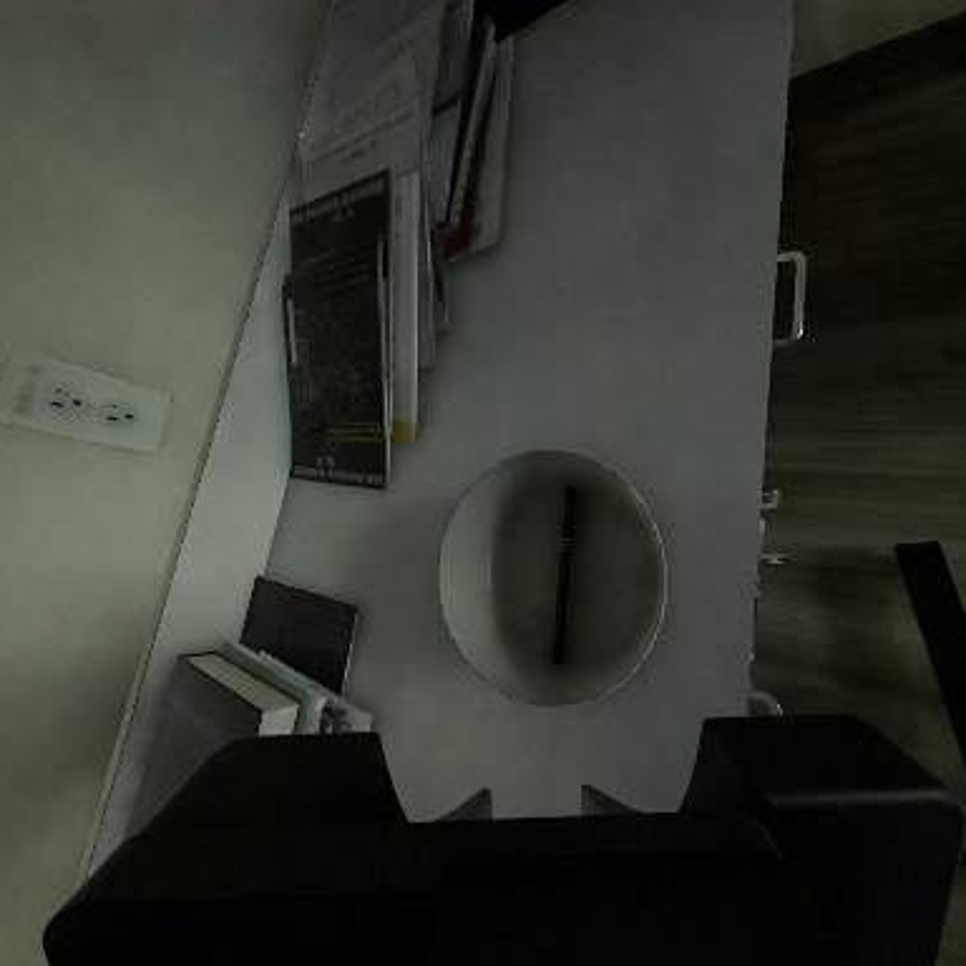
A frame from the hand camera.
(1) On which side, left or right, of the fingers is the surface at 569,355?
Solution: right
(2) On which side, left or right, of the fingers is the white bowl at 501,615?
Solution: left
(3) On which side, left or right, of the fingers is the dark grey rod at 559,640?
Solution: right
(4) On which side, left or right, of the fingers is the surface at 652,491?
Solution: right
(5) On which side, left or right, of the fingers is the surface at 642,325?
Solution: right
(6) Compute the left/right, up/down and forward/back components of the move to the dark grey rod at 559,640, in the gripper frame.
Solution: right 2.6 cm / down 3.8 cm / forward 15.0 cm
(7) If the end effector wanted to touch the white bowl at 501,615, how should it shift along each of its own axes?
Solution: left 1.8 cm / down 4.0 cm / forward 18.8 cm
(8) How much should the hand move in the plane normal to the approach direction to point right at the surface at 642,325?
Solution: right 10.4 cm / up 20.2 cm
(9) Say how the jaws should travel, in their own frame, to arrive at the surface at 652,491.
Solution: right 10.1 cm / up 6.7 cm / forward 18.5 cm
